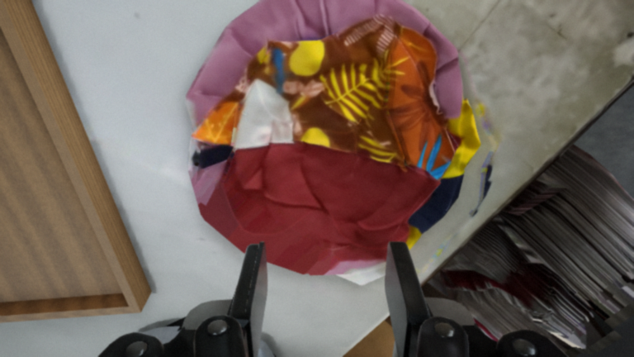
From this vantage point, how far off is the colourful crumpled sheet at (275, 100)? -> Roughly 0.273 m from the viewpoint.
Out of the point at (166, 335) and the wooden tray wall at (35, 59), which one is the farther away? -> The point at (166, 335) is farther.
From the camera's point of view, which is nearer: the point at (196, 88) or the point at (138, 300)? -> The point at (196, 88) is in front.
